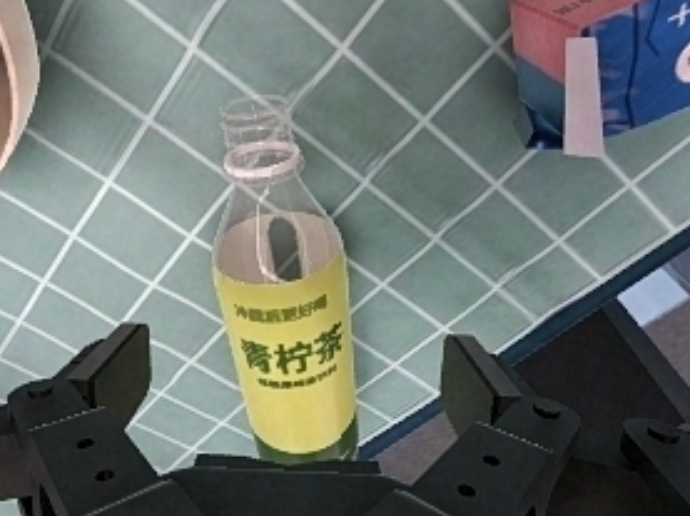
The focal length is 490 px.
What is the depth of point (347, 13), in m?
0.192
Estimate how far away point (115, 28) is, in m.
0.197
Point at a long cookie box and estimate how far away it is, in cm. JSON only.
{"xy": [636, 46], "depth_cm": 14.2}
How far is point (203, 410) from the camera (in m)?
0.325
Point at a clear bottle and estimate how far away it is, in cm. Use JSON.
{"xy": [300, 405], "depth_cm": 22.9}
